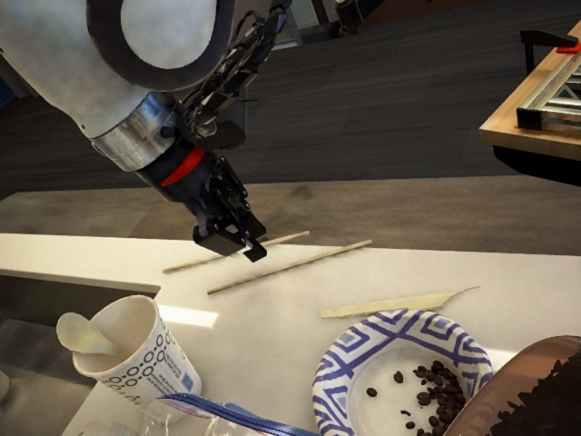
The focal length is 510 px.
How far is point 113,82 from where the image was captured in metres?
0.437

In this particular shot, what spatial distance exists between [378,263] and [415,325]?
0.403 feet

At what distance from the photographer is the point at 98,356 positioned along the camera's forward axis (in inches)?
19.58

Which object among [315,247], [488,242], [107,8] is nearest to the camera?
[107,8]

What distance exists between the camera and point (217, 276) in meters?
0.660

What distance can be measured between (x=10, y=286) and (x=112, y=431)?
60.1 centimetres

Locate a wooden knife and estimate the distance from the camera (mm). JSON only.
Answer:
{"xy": [426, 299], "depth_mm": 510}

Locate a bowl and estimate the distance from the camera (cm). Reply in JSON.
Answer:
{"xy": [369, 342], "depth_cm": 47.4}

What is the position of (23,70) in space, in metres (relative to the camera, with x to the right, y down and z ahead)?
(-0.220, -0.122, 0.418)

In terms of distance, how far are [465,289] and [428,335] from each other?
7.9 cm

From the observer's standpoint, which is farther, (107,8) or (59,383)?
(59,383)

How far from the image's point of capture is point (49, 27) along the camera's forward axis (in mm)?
399

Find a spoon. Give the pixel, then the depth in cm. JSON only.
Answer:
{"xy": [68, 323], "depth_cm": 47.8}

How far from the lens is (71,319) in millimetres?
481

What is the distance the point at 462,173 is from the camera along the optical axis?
194.9 cm

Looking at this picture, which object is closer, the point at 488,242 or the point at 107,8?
the point at 107,8

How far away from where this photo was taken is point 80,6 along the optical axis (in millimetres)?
414

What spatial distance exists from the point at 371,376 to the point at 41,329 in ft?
2.556

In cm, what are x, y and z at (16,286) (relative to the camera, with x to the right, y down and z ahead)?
(-50.1, 12.6, 92.9)

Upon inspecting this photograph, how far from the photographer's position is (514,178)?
1.826 metres

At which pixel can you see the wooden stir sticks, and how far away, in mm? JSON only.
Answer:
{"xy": [362, 245], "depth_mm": 600}
